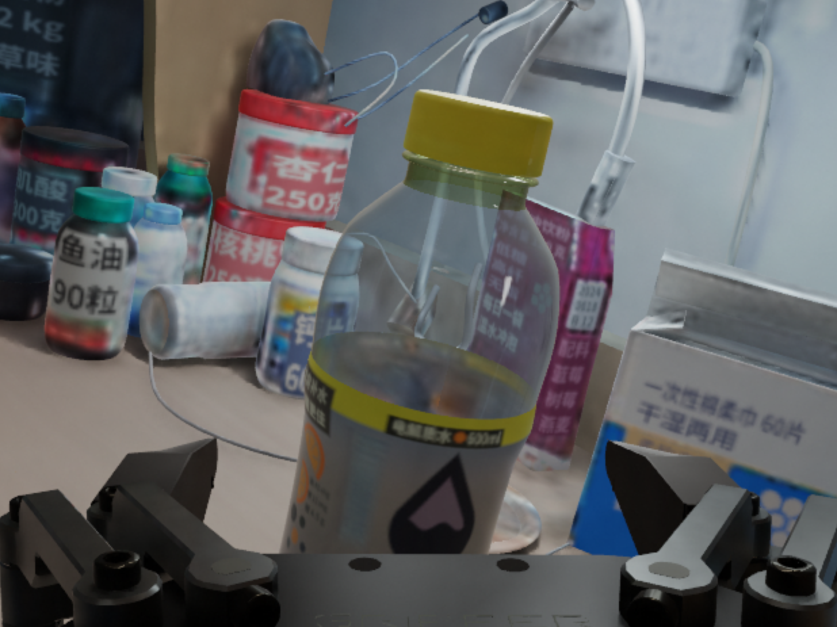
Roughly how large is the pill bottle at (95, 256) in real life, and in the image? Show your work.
Physical size ≈ 11.5 cm
Endpoints: (81, 360), (105, 188)
Size in the image = √((105 − 81)² + (360 − 188)²) = 174 px
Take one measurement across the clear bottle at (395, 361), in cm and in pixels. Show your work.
Physical size ≈ 6.6 cm
Endpoints: (311, 346), (540, 388)
Size in the image = √((540 − 311)² + (388 − 346)²) = 233 px
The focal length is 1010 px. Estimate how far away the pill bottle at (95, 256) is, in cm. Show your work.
Depth = focal length × physical size ÷ size in the image = 1010 × 11.5 ÷ 174 = 66.8 cm
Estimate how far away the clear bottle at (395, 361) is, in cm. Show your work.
Depth = focal length × physical size ÷ size in the image = 1010 × 6.6 ÷ 233 = 28.6 cm
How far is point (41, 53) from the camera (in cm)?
91.1
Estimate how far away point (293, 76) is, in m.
0.800
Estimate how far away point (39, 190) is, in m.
0.786
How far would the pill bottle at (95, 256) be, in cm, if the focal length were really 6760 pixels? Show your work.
Depth = focal length × physical size ÷ size in the image = 6760 × 11.5 ÷ 174 = 446.8 cm
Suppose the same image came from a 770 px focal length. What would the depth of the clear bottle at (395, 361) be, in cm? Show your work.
Depth = focal length × physical size ÷ size in the image = 770 × 6.6 ÷ 233 = 21.8 cm
